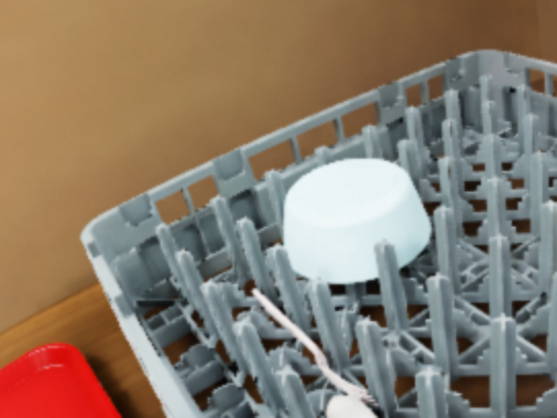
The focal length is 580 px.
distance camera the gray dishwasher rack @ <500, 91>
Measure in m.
~0.627 m
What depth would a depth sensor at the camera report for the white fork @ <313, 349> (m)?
~0.375 m
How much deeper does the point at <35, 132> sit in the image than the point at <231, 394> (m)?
~0.148 m
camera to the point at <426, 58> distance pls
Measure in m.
~0.687 m
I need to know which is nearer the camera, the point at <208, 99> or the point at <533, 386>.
the point at <533, 386>
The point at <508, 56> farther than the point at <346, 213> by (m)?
~0.205 m
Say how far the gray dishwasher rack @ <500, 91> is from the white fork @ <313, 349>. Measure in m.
~0.414 m
